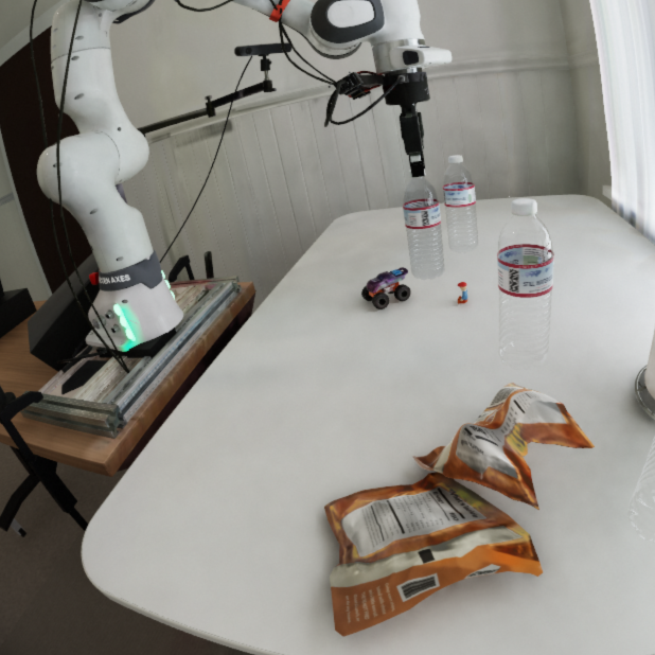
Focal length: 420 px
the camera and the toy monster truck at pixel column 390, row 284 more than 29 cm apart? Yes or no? yes
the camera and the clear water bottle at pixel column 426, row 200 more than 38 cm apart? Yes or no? yes
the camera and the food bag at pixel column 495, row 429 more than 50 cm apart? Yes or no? no
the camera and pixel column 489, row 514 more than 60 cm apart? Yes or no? no
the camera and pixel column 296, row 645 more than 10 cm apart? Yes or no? yes
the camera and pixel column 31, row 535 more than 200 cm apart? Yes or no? no
